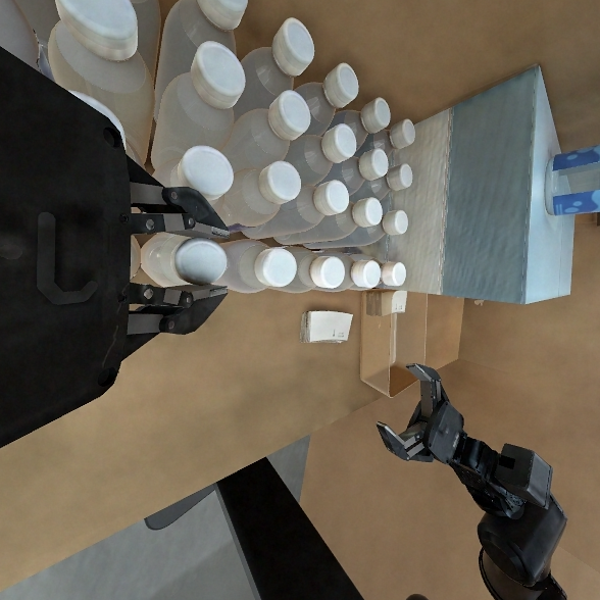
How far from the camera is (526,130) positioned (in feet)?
0.608

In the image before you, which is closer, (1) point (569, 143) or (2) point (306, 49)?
(2) point (306, 49)

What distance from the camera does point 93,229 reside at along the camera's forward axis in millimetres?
65

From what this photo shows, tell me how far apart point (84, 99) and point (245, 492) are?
0.900 meters

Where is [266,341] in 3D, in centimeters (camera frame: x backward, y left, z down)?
(-42.8, 4.8, 5.9)

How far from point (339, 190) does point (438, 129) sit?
7.70 inches

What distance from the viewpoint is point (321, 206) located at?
20.9cm

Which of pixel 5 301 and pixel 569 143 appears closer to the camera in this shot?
pixel 5 301

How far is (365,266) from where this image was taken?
24.4cm

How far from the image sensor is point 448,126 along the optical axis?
0.791ft

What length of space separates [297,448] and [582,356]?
1517 millimetres

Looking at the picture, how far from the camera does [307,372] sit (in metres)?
0.495

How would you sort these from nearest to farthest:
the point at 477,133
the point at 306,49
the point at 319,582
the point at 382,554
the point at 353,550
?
the point at 306,49 < the point at 477,133 < the point at 319,582 < the point at 382,554 < the point at 353,550

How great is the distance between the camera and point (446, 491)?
1011 millimetres

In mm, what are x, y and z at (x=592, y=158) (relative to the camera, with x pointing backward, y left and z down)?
(-191, -317, -155)

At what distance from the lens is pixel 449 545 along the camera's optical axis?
100.0 cm

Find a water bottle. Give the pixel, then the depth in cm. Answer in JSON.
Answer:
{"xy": [179, 122], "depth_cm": 17.0}

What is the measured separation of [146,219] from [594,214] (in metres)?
1.104
